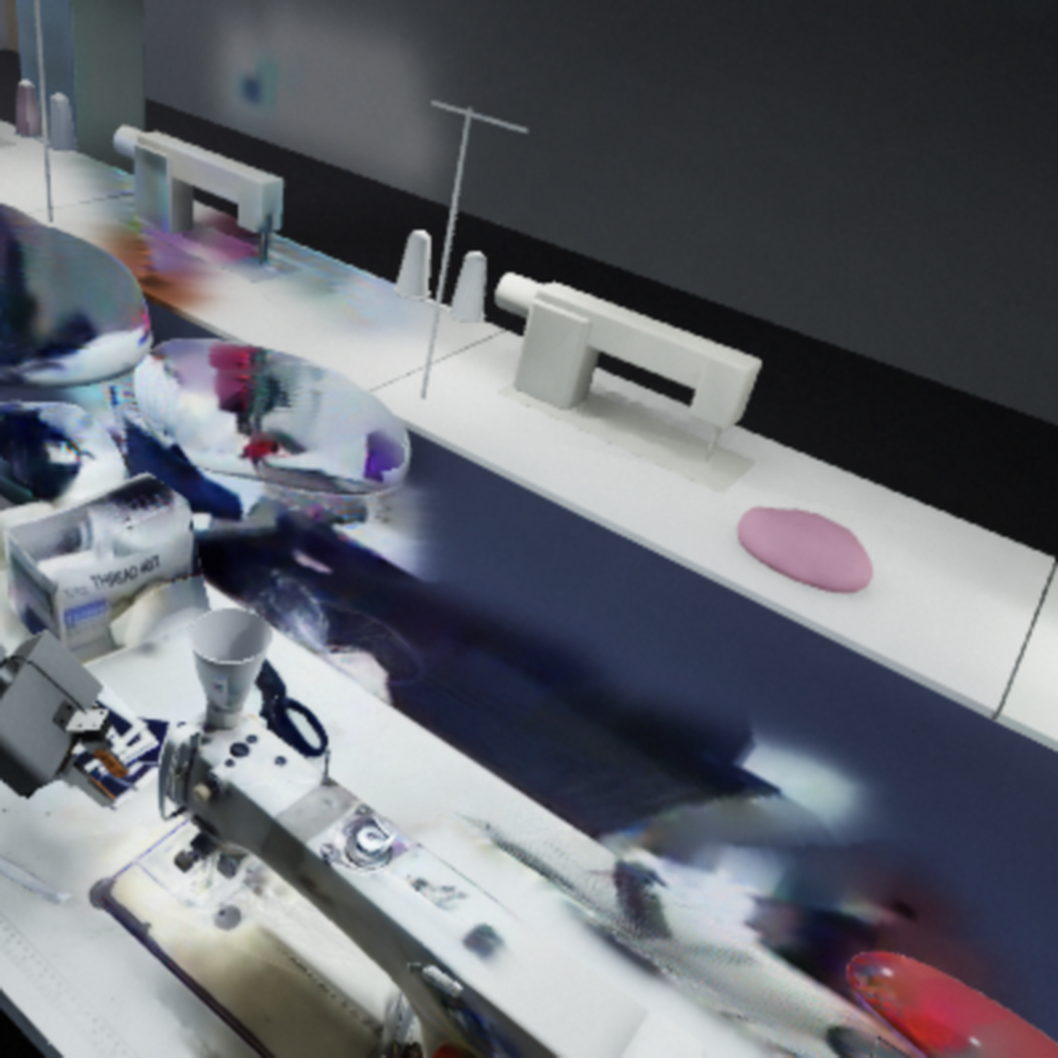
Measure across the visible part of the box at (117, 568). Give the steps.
Physical size ≈ 24.4 cm
Edges: (13, 609), (195, 538)
Apparent size = √((195 - 13)² + (609 - 538)²) = 195 px
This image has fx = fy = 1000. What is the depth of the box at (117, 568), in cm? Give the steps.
Depth = focal length · physical size / apparent size = 1000 · 24.4 / 195 = 125.1 cm
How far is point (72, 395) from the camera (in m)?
1.802
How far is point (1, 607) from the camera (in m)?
1.294
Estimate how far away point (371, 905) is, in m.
0.766
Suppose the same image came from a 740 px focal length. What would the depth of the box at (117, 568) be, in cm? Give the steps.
Depth = focal length · physical size / apparent size = 740 · 24.4 / 195 = 92.6 cm
